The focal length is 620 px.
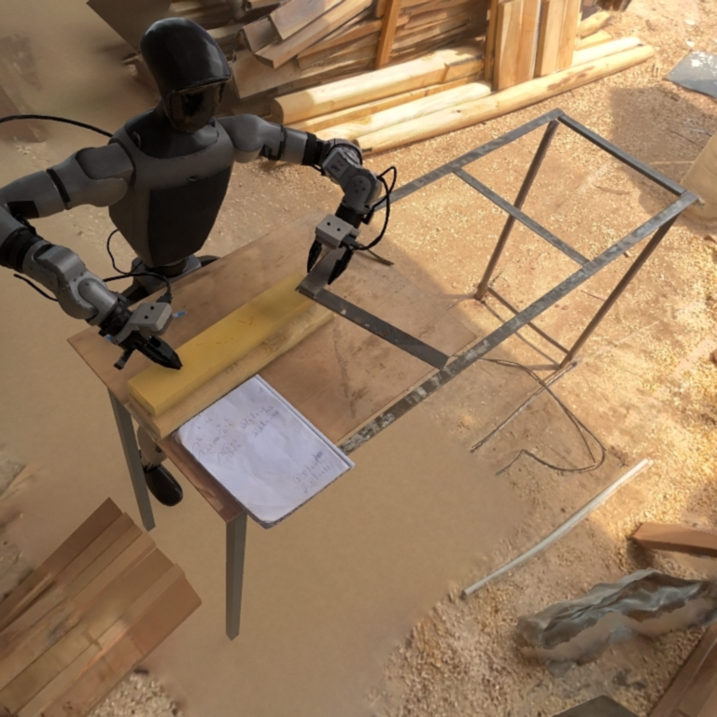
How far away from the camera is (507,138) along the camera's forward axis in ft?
5.68

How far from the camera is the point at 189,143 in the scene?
106.6 cm

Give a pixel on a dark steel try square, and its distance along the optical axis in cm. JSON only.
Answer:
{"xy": [334, 304], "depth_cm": 111.8}

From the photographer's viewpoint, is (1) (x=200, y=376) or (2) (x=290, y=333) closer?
(1) (x=200, y=376)

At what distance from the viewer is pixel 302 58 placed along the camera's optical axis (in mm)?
2668

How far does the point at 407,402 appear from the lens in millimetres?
1148

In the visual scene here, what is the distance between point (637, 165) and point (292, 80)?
5.229 ft

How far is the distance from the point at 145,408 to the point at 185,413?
63mm

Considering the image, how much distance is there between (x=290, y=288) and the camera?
1.18 m

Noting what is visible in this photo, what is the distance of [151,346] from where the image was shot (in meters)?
0.99

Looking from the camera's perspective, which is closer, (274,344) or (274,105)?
(274,344)

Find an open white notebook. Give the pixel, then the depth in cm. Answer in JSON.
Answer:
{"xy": [282, 455], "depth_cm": 101.9}

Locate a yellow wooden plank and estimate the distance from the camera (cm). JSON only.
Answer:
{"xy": [162, 386], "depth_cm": 100.3}

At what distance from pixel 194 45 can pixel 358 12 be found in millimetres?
2009

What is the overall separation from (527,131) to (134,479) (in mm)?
1405

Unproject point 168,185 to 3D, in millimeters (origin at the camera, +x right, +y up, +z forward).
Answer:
(-325, 297, 1069)

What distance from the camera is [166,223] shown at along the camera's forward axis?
3.715 ft

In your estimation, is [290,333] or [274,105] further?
[274,105]

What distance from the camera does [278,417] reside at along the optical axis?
3.478 ft

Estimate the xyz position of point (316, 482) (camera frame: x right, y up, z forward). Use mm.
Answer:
(-66, -198, 999)
